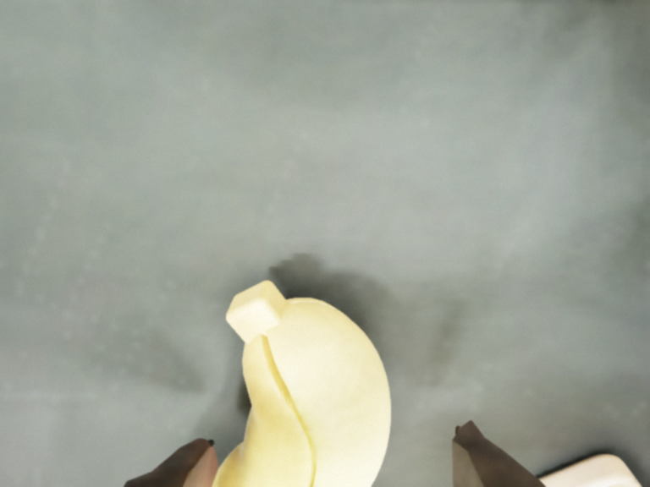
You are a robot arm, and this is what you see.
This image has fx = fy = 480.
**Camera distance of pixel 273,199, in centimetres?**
Approx. 11.1 centimetres

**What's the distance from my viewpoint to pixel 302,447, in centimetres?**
Approx. 10.2 centimetres

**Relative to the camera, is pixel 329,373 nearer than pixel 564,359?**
Yes

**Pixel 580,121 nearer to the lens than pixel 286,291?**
Yes

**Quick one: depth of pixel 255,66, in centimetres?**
Approx. 9.6 centimetres

